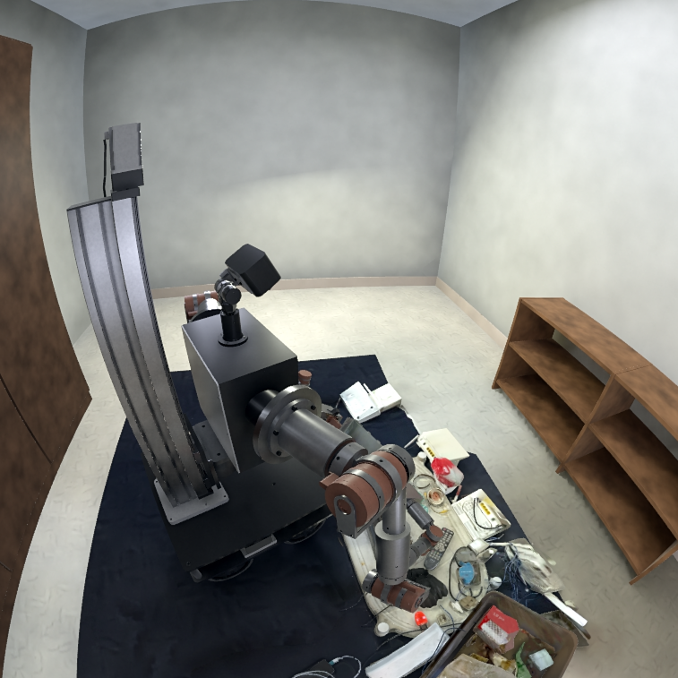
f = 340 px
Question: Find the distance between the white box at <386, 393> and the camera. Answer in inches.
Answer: 71.8

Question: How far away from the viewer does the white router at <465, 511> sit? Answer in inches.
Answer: 46.8

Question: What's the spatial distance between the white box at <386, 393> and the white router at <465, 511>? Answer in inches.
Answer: 31.2

